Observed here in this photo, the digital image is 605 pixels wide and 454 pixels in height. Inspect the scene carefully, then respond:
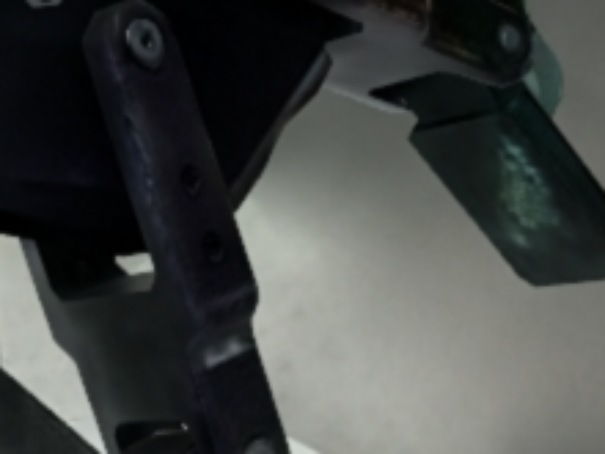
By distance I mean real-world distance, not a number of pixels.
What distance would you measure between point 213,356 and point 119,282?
24 mm

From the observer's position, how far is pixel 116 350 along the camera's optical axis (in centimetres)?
23.3

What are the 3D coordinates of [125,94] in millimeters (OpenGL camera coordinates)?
(-22, 16, -216)

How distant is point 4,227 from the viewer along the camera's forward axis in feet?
0.740

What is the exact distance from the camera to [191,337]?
0.221m

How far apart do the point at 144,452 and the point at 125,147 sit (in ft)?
0.144

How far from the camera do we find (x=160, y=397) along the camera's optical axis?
0.752 ft

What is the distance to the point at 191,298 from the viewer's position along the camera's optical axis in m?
0.219

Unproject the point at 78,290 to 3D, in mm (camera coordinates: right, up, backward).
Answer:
(-31, -9, -241)

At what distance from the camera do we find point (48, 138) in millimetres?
215

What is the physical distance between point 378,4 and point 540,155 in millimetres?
44

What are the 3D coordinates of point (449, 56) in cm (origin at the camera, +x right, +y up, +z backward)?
(2.2, 2.5, -26.2)

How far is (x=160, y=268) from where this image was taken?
221 millimetres

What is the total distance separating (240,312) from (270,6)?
0.045 meters

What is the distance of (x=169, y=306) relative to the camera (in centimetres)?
22.2

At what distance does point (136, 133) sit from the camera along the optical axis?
0.217 m
